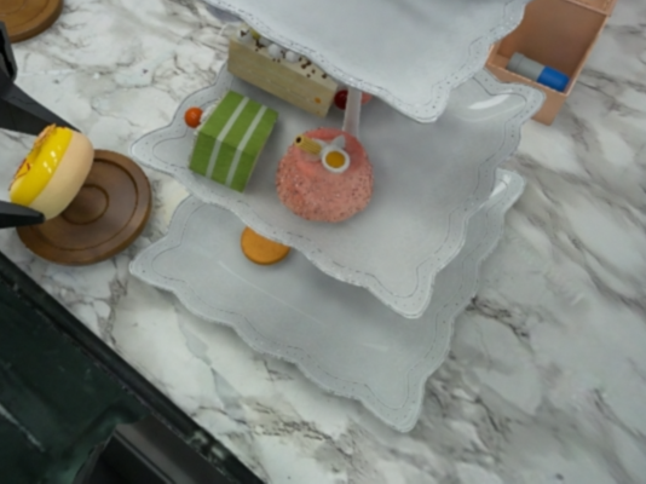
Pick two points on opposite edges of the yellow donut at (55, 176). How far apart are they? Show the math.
Real size ≈ 5.9 cm
Opposite edges: (30, 208), (77, 132)
Size in pixels = √((77 - 30)² + (208 - 132)²) = 89 px
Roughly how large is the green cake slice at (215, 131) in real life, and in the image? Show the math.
Real size ≈ 5.1 cm
Opposite edges: (184, 117), (261, 153)
Size in pixels = √((261 - 184)² + (153 - 117)²) = 85 px
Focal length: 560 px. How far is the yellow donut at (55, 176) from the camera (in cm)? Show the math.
Distance from the camera = focal length · real size / size in pixels = 560 · 5.9 / 89 = 37.1 cm
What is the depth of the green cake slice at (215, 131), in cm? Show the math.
Distance from the camera = focal length · real size / size in pixels = 560 · 5.1 / 85 = 33.6 cm
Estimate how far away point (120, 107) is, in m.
0.54
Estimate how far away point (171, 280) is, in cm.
43.4
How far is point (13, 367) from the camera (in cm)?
41.4
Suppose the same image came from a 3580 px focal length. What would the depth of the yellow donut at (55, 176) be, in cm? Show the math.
Distance from the camera = focal length · real size / size in pixels = 3580 · 5.9 / 89 = 237.3 cm
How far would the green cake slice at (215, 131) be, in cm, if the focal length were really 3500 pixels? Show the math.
Distance from the camera = focal length · real size / size in pixels = 3500 · 5.1 / 85 = 210.0 cm
